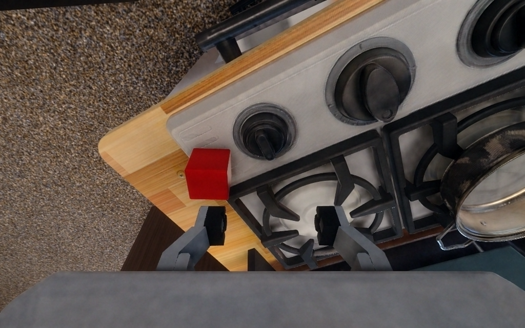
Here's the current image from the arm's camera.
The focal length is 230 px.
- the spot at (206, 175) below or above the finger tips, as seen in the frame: Above
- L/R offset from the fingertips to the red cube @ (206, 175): Left 4.4 cm
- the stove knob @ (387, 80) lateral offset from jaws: Right 6.7 cm
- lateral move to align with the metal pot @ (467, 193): Right 12.8 cm
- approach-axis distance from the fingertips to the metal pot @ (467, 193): 1.0 cm
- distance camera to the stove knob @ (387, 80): 13.5 cm
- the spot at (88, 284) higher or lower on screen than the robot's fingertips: Lower
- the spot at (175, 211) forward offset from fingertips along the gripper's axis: 6.8 cm
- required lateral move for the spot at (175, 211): Left
